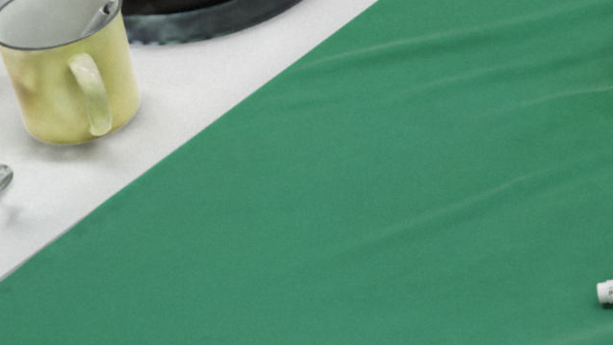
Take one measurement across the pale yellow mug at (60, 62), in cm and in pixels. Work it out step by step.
Physical size ~ 8.7 cm
Edge pixels: (7, 74), (129, 49)
Size in pixels = sqrt((129 - 7)**2 + (74 - 49)**2) = 125 px
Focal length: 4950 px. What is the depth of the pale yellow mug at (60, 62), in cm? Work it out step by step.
Depth = focal length * physical size / size in pixels = 4950 * 8.7 / 125 = 344.5 cm
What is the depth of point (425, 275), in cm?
322.2
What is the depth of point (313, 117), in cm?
342.4
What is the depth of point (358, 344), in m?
3.163
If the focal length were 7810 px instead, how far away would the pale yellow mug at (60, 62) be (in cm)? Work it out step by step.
Depth = focal length * physical size / size in pixels = 7810 * 8.7 / 125 = 543.6 cm
